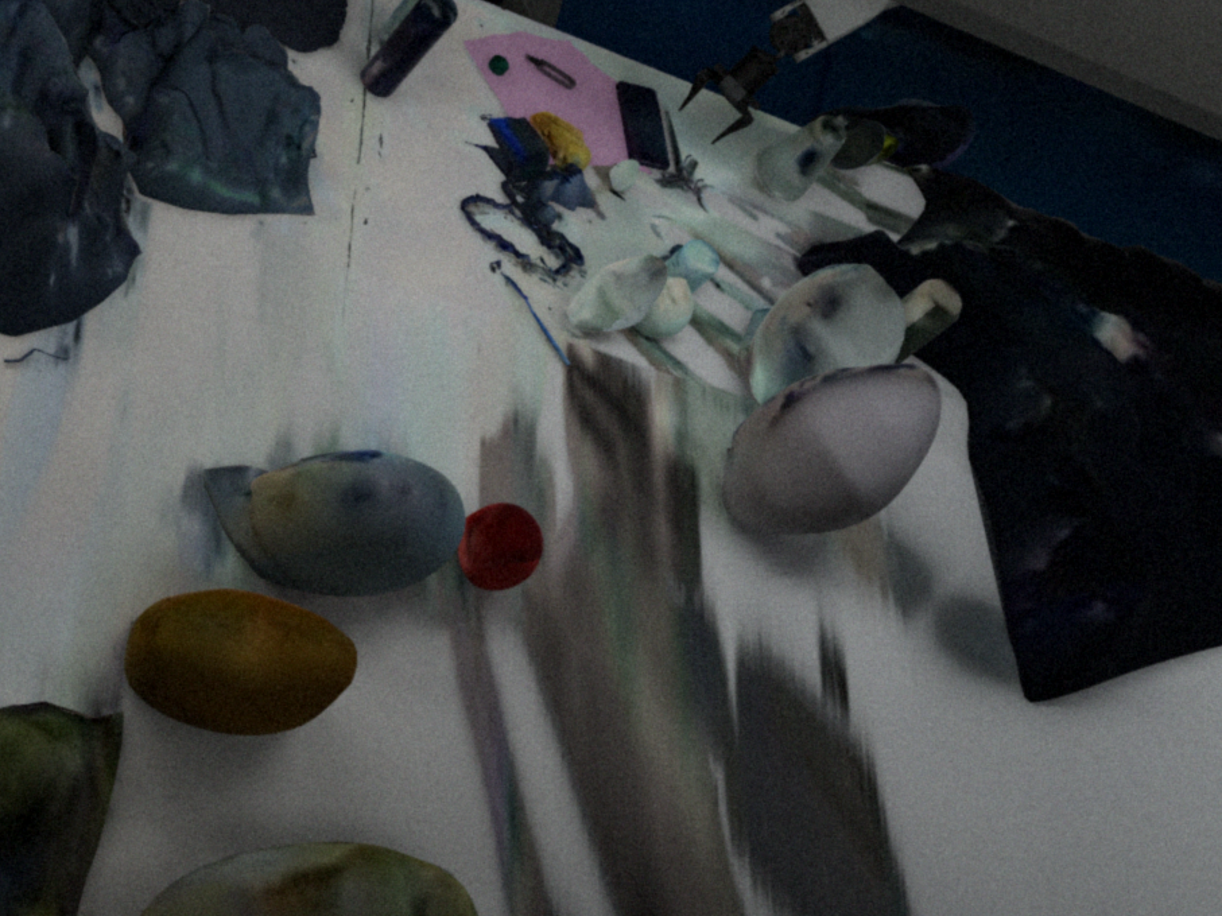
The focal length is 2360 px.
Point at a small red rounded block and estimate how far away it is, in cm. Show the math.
Location: (503, 540)
Opposite edges: (489, 589), (513, 503)
Apparent span = √((513 - 489)² + (589 - 503)²) = 89 px
Actual span ≈ 12.8 cm
Distance from the camera = focal length × actual span / apparent span = 2360 × 12.8 / 89 = 339.4 cm
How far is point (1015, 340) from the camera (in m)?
4.25
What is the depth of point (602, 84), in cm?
418.2
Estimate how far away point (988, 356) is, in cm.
423.7
